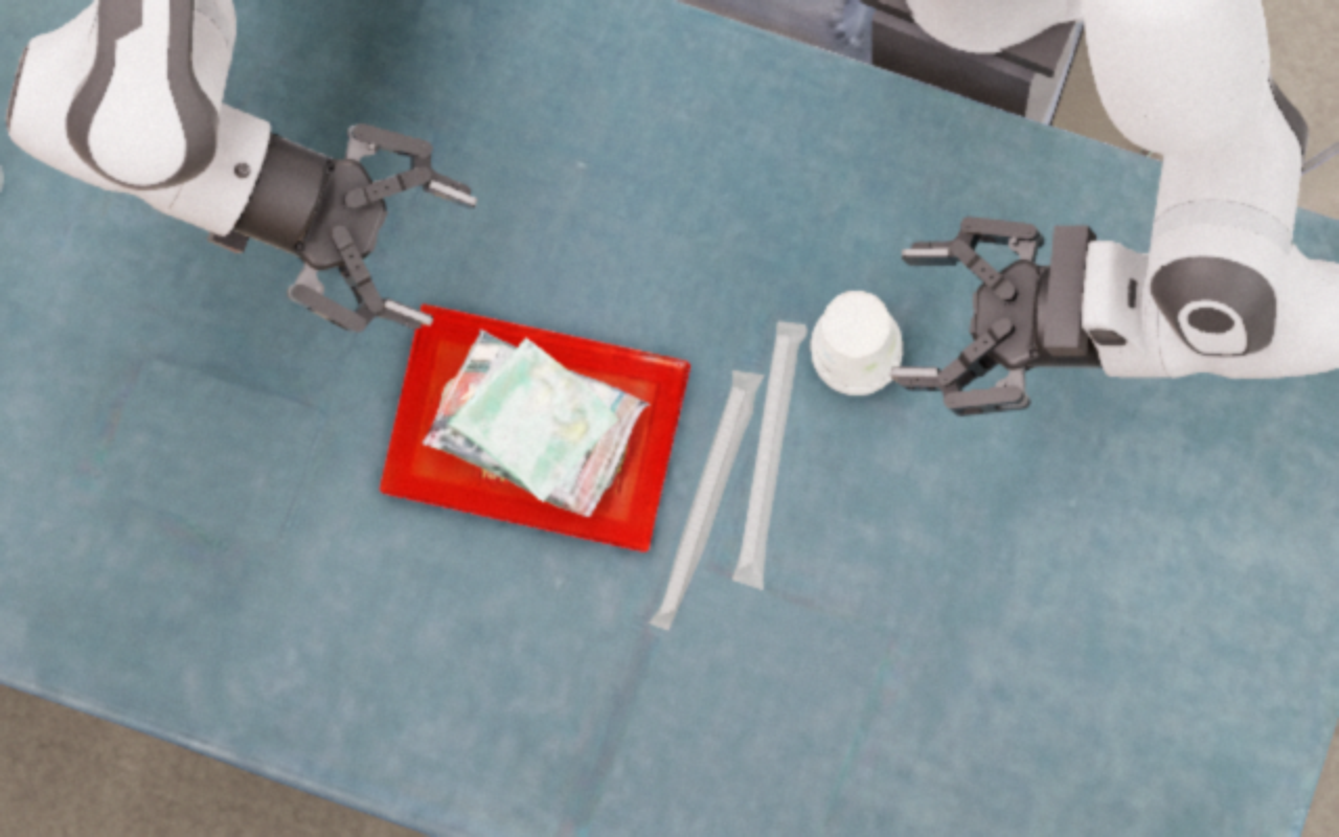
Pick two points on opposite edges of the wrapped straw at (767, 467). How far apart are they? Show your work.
Real span ≈ 21.5 cm
Endpoints: (747, 585), (792, 322)
Span in the image = √((792 − 747)² + (585 − 322)²) = 267 px
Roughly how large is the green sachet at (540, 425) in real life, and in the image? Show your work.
Real span ≈ 9.7 cm
Endpoints: (489, 378), (578, 460)
Span in the image = √((578 − 489)² + (460 − 378)²) = 121 px
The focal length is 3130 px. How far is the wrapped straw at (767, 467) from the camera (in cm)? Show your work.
Distance from the camera = focal length × real span / span in the image = 3130 × 21.5 / 267 = 252.0 cm
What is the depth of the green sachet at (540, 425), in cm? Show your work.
Distance from the camera = focal length × real span / span in the image = 3130 × 9.7 / 121 = 250.9 cm
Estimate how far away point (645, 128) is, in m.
2.551
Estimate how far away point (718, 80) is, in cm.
255.4
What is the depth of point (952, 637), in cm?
245.9
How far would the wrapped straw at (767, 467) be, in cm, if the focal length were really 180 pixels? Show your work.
Distance from the camera = focal length × real span / span in the image = 180 × 21.5 / 267 = 14.5 cm
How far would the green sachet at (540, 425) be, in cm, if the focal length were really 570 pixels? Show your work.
Distance from the camera = focal length × real span / span in the image = 570 × 9.7 / 121 = 45.7 cm
